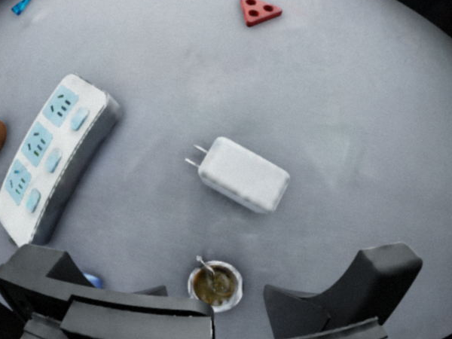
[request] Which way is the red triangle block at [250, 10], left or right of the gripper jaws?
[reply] right
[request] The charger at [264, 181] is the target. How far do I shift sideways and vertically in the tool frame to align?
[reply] right by 0.031 m, up by 0.077 m
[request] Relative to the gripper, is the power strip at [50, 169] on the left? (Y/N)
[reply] Y
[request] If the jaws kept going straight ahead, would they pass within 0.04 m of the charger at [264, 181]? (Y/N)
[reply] N
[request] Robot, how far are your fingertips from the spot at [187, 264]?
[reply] 0.040 m
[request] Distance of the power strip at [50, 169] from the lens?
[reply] 0.151 m
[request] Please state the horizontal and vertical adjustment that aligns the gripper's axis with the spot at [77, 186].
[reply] left by 0.130 m, up by 0.054 m
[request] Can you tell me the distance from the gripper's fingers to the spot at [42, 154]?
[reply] 0.184 m
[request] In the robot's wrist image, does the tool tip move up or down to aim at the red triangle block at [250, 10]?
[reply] up
